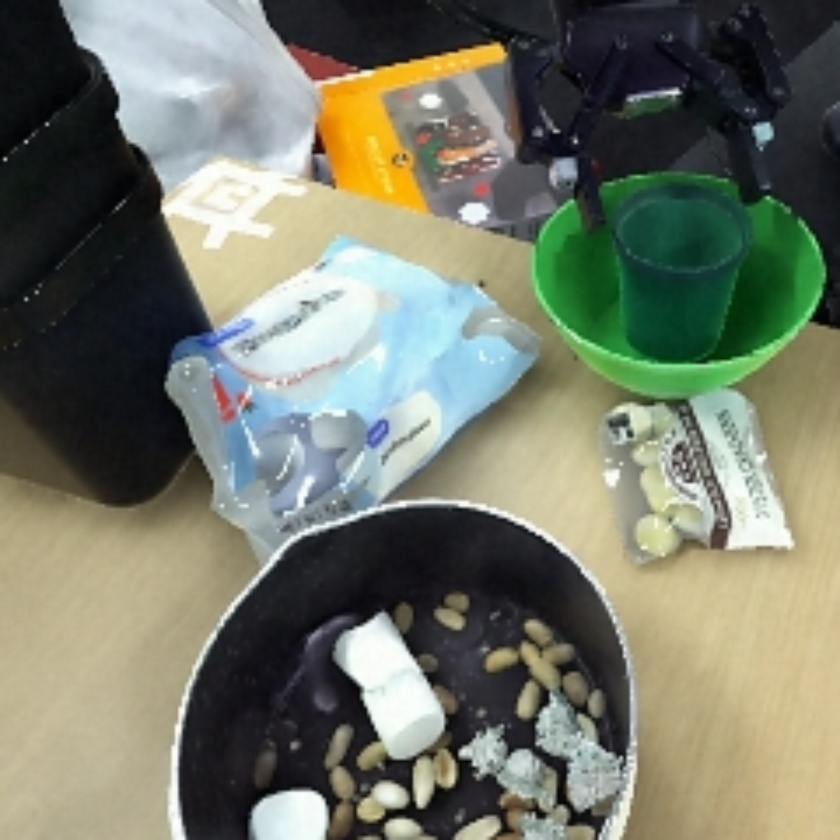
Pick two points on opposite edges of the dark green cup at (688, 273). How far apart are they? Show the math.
True size ~ 6.2 cm
Edge pixels: (619, 273), (737, 273)
Size in the image = 737 - 619 = 118 px
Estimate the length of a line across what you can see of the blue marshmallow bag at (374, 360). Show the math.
True size ~ 18.1 cm
Edge pixels: (209, 472), (478, 290)
Size in the image = sqrt((478 - 209)**2 + (472 - 290)**2) = 325 px
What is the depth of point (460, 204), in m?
0.83
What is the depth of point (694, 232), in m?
0.48
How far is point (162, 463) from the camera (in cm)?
42.4
